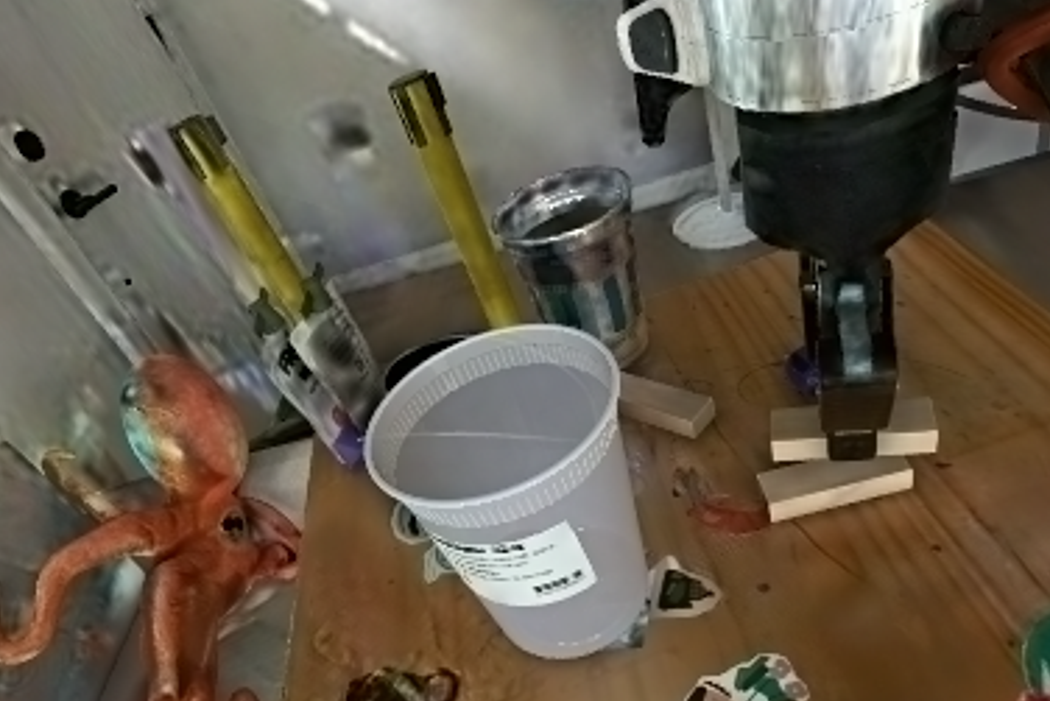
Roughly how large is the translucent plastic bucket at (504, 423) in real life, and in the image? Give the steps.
Actual size ≈ 16.2 cm
Edges: (438, 353), (646, 597)
Size in pixels = √((646 - 438)² + (597 - 353)²) = 321 px
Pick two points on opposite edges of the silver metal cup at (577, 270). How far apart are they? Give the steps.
Actual size ≈ 7.8 cm
Edges: (520, 276), (636, 265)
Size in pixels = √((636 - 520)² + (276 - 265)²) = 117 px
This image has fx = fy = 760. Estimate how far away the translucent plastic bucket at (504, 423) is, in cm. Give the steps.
Depth = focal length · actual size / size in pixels = 760 · 16.2 / 321 = 38.4 cm
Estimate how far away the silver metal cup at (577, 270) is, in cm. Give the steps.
Depth = focal length · actual size / size in pixels = 760 · 7.8 / 117 = 50.7 cm
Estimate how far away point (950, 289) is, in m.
0.509
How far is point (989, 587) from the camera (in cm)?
35.1
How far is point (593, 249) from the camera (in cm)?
47.6
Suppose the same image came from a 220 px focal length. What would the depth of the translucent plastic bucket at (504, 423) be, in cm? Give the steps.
Depth = focal length · actual size / size in pixels = 220 · 16.2 / 321 = 11.1 cm
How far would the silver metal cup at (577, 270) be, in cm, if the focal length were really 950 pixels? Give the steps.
Depth = focal length · actual size / size in pixels = 950 · 7.8 / 117 = 63.3 cm
